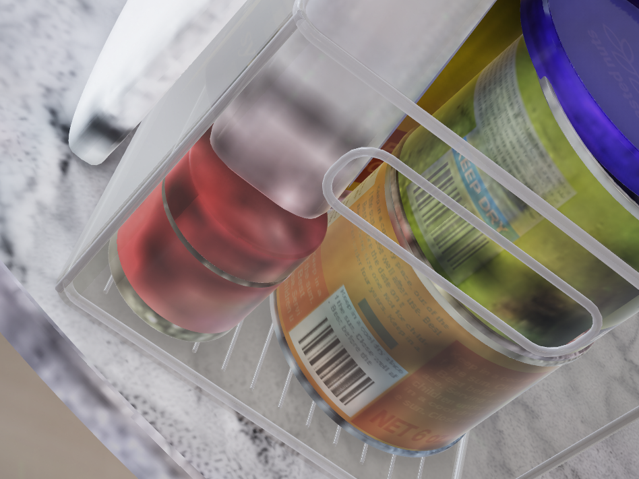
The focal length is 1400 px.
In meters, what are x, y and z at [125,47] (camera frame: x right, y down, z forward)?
(-0.060, -0.059, 0.432)

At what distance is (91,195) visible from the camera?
430mm

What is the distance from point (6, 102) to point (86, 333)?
0.082 m

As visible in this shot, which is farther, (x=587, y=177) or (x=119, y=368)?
(x=119, y=368)

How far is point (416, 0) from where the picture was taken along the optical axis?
343 millimetres

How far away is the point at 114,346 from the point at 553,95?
0.143m

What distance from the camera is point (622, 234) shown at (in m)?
0.362

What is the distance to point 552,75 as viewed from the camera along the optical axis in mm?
361

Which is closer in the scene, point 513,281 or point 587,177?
point 587,177

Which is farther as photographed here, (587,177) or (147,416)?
(147,416)

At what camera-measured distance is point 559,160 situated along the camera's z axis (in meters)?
0.360

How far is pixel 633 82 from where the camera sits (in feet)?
1.274

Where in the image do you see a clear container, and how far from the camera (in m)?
[191, 300], 0.386 m

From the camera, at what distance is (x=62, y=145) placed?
0.434m

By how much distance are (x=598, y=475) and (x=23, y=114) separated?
240 millimetres

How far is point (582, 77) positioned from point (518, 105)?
19 mm

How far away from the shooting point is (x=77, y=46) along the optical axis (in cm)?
46.4

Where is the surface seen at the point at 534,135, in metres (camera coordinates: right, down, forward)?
(0.056, -0.027, 0.364)
